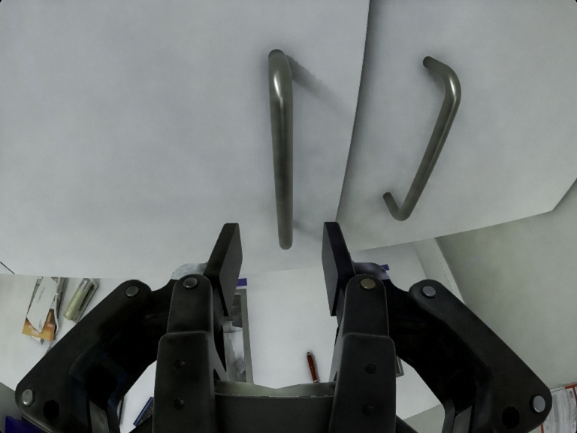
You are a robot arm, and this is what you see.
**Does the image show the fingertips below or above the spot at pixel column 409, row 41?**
Below

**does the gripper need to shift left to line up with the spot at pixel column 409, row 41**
No

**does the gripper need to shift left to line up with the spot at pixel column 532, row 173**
No

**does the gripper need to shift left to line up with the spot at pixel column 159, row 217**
Yes

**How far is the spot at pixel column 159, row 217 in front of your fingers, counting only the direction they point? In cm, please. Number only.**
3.5

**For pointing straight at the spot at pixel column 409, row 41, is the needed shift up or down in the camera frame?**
up

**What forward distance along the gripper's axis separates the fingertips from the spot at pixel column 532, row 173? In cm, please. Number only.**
8.2

